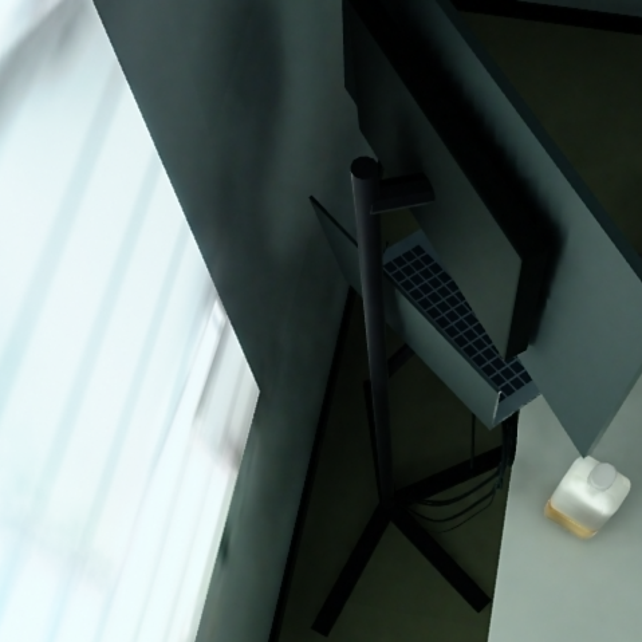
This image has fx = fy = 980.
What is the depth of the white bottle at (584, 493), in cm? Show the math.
Actual span ≈ 8.3 cm
Opposite edges: (562, 479), (613, 513)
Apparent span = √((613 − 562)² + (513 − 479)²) = 61 px
Depth = focal length × actual span / apparent span = 980 × 8.3 / 61 = 133.3 cm
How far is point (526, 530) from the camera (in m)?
1.516
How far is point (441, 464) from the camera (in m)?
2.321
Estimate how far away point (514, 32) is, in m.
2.870
